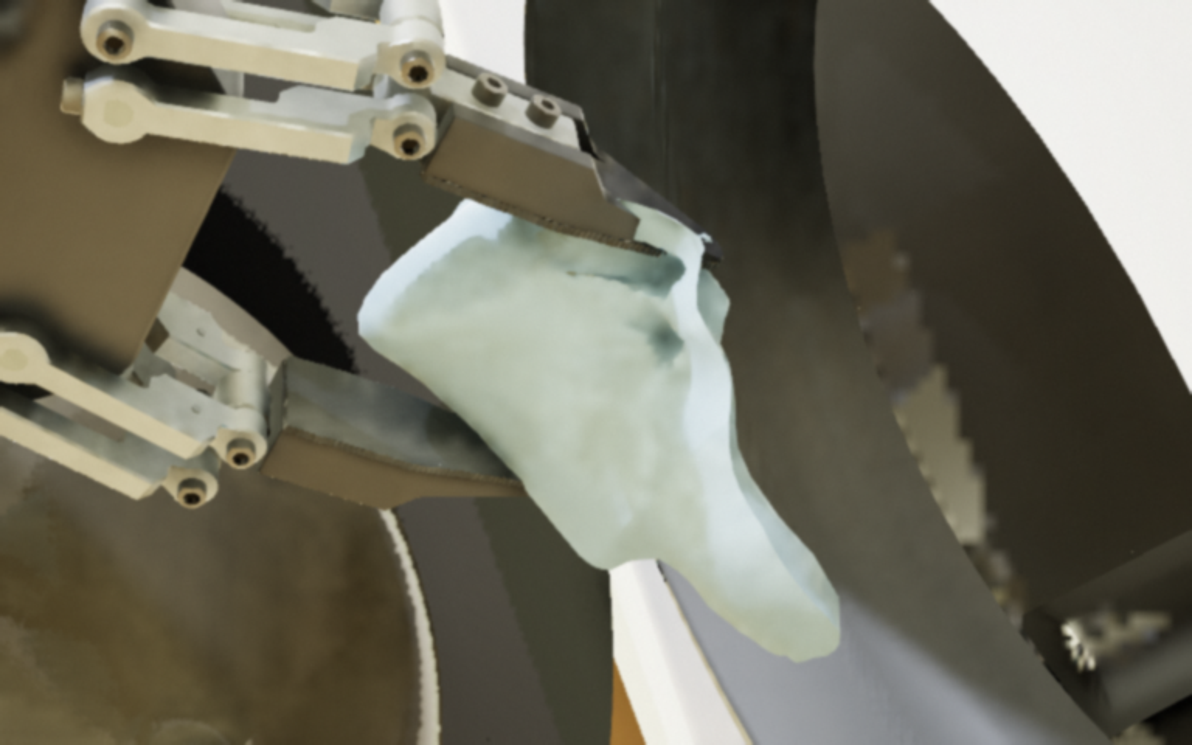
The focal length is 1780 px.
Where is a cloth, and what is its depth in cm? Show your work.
Pixel: (540, 384)
Edge pixels: (456, 208), (828, 580)
Apparent size = sqrt((828 - 456)^2 + (580 - 208)^2) = 526 px
Physical size: about 9.4 cm
Depth = focal length * physical size / apparent size = 1780 * 9.4 / 526 = 31.8 cm
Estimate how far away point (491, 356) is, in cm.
32.3
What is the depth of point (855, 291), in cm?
70.4
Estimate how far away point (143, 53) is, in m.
0.26
